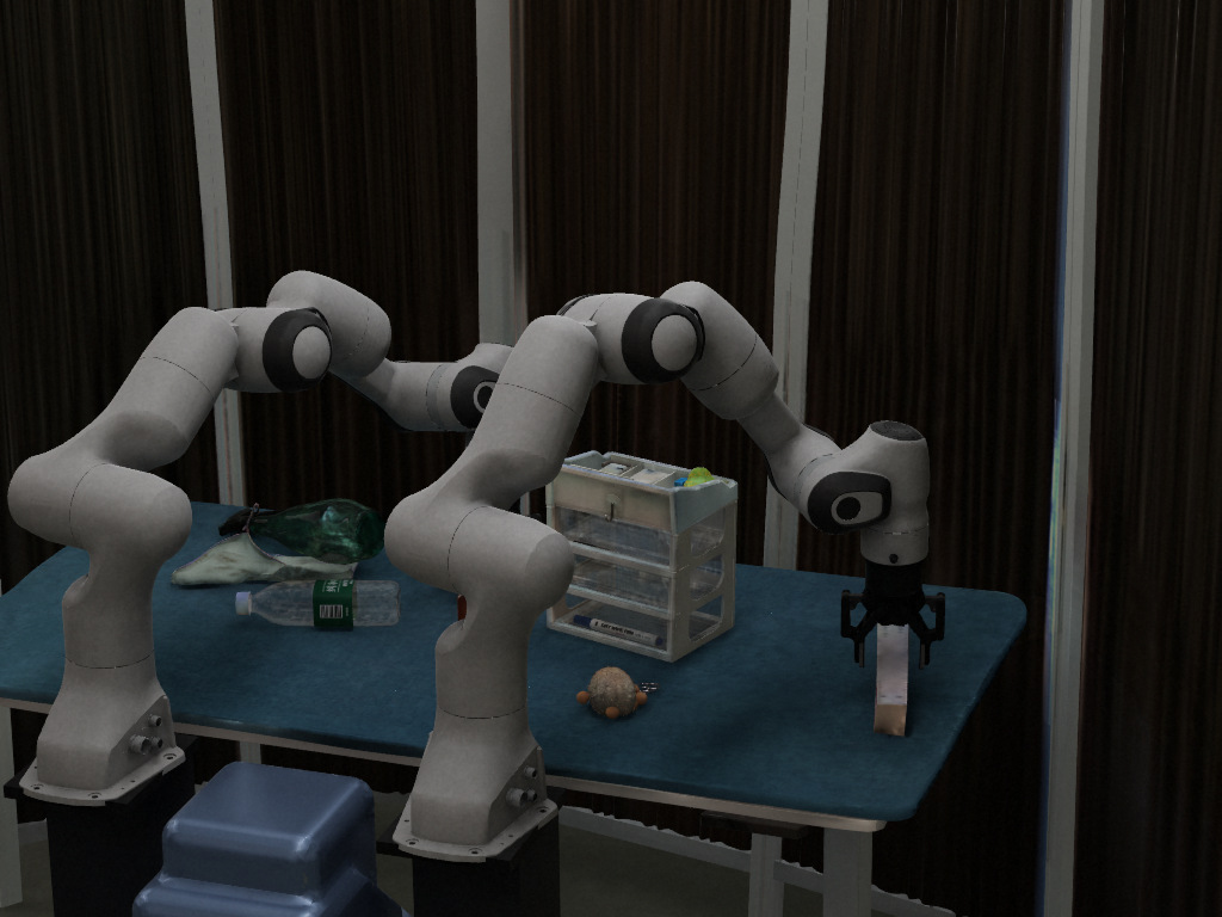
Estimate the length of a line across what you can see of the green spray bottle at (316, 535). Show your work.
Physical size ≈ 8.3 cm
Opposite edges: (314, 557), (320, 500)
Size in pixels = √((320 - 314)² + (557 - 500)²) = 57 px
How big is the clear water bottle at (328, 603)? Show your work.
Physical size ≈ 21.5 cm
Opposite edges: (248, 603), (400, 603)
Size in pixels = 400 - 248 = 152 px
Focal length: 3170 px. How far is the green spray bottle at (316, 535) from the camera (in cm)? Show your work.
Distance = focal length · physical size / size in pixels = 3170 · 8.3 / 57 = 461.6 cm
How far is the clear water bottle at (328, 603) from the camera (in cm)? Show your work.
Distance = focal length · physical size / size in pixels = 3170 · 21.5 / 152 = 448.4 cm
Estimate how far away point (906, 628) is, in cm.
429.5
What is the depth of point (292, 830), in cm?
377.4
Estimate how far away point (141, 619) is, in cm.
393.7
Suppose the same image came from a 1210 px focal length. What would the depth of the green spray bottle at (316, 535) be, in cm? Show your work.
Distance = focal length · physical size / size in pixels = 1210 · 8.3 / 57 = 176.2 cm
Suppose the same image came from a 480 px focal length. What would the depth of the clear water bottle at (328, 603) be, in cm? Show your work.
Distance = focal length · physical size / size in pixels = 480 · 21.5 / 152 = 67.9 cm
